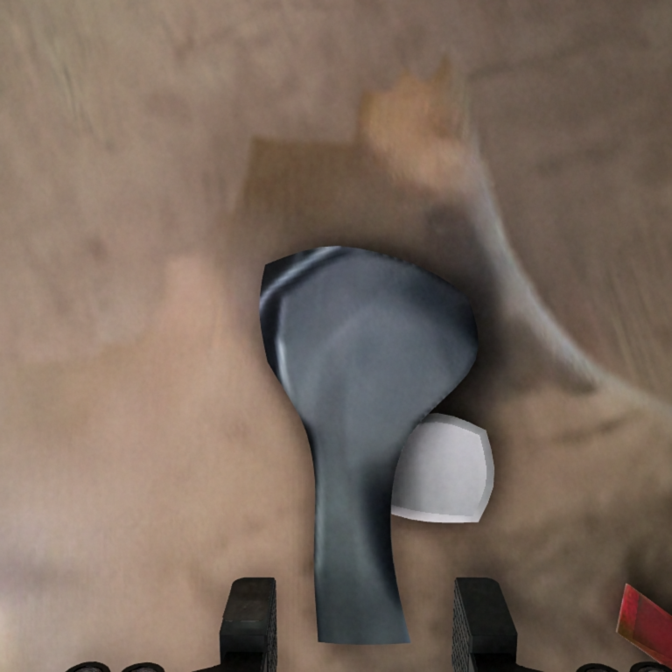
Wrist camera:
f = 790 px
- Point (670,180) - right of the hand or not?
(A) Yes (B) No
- A
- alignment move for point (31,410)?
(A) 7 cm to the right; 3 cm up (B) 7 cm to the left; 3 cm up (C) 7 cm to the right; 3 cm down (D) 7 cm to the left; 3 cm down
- B
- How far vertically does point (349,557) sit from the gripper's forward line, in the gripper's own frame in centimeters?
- 1 cm up
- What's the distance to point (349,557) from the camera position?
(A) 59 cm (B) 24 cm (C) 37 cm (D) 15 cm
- D
